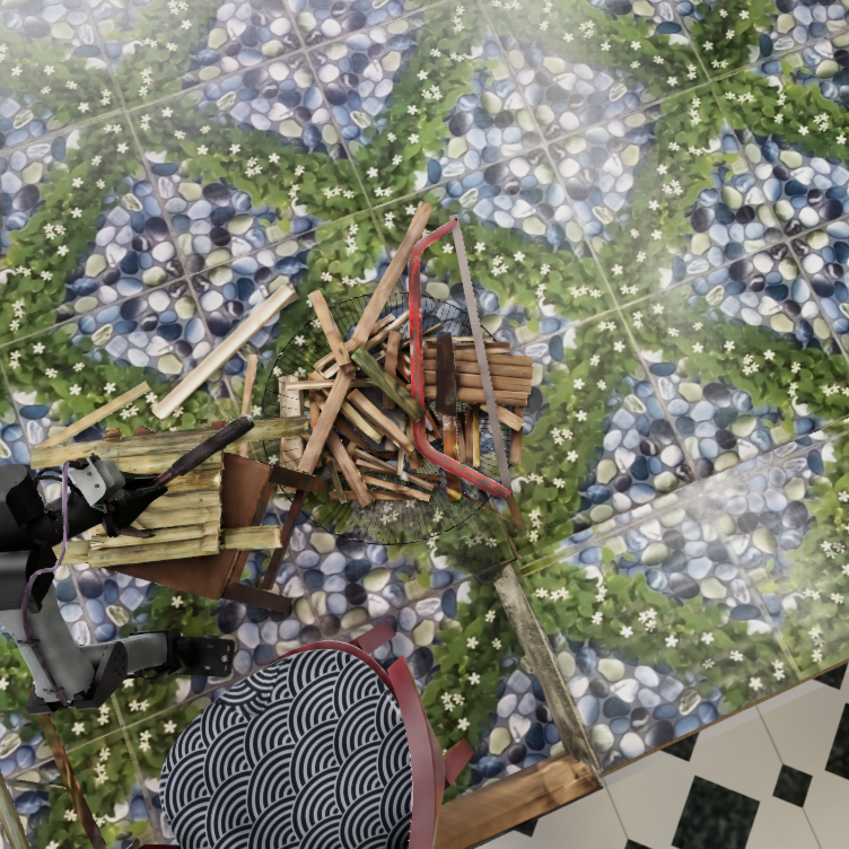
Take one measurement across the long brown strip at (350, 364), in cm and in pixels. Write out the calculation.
Actual size ~ 59.6 cm
Edge pixels: (302, 470), (425, 202)
Size in the image = sqrt((425 - 302)**2 + (470 - 202)**2) = 295 px
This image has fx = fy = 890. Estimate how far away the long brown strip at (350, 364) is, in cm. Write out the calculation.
Distance from the camera = focal length * actual size / size in the image = 890 * 59.6 / 295 = 179.8 cm
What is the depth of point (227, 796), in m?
1.304
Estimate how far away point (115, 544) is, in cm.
134.5
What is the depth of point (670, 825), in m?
1.550
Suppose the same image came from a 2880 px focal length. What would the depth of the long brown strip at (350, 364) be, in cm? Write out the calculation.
Distance from the camera = focal length * actual size / size in the image = 2880 * 59.6 / 295 = 581.9 cm
